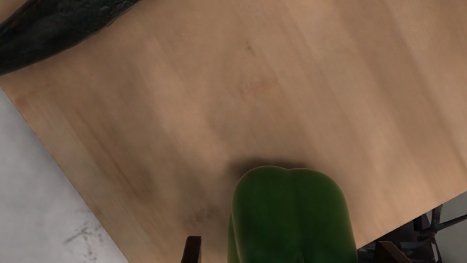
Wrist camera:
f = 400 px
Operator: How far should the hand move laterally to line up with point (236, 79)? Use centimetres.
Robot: 2.6 centimetres left
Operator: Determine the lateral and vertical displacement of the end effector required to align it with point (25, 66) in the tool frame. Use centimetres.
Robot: 14.1 centimetres left, then 9.1 centimetres up
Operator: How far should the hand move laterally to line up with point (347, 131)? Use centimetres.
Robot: 4.1 centimetres right
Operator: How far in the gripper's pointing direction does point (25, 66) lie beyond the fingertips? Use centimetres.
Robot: around 3.2 centimetres
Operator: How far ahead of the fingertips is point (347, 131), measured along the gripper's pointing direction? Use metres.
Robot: around 0.048 metres
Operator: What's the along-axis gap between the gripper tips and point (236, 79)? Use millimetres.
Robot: around 48 millimetres
